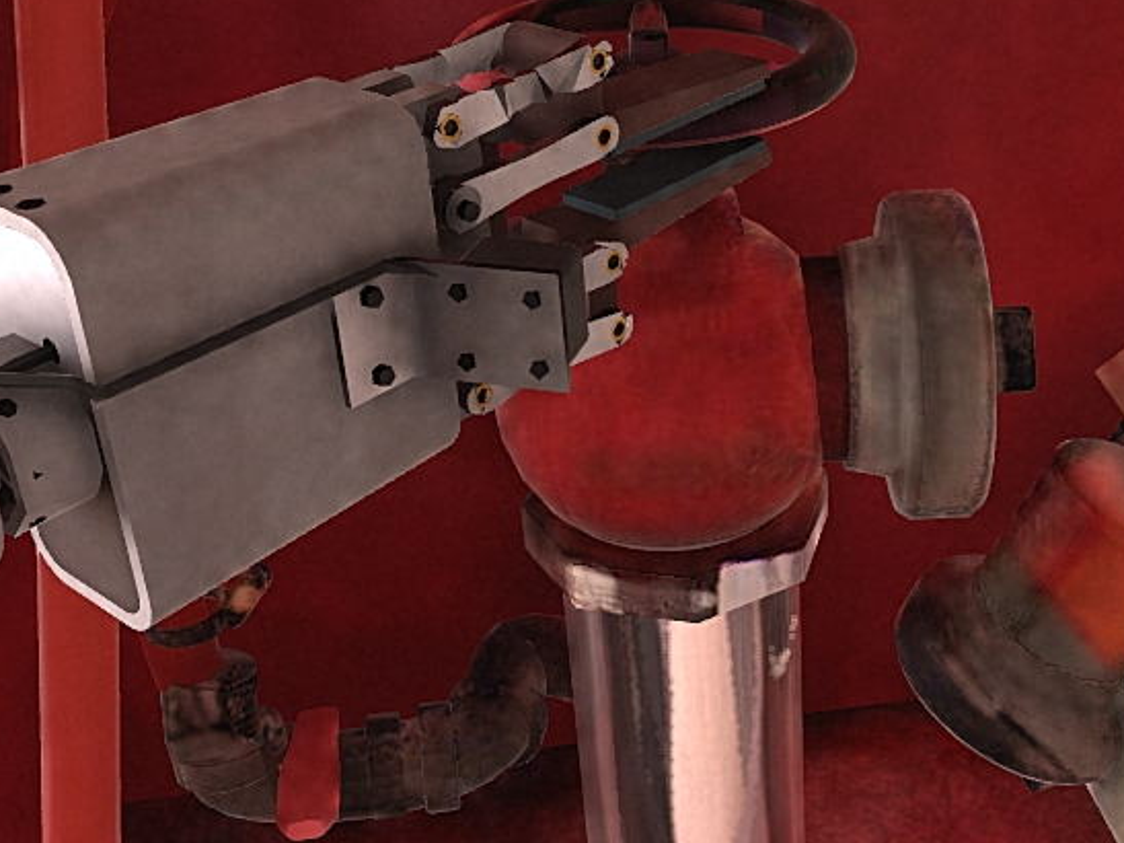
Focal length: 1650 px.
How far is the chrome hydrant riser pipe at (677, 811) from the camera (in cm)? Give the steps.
Actual span ≈ 7.9 cm
Edges: (585, 817), (803, 804)
Span in pixels = sqrt((803 - 585)^2 + (817 - 804)^2) = 218 px
Distance = focal length * actual span / span in pixels = 1650 * 7.9 / 218 = 59.8 cm
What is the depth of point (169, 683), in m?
0.543
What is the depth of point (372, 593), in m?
0.687
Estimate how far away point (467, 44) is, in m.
0.383
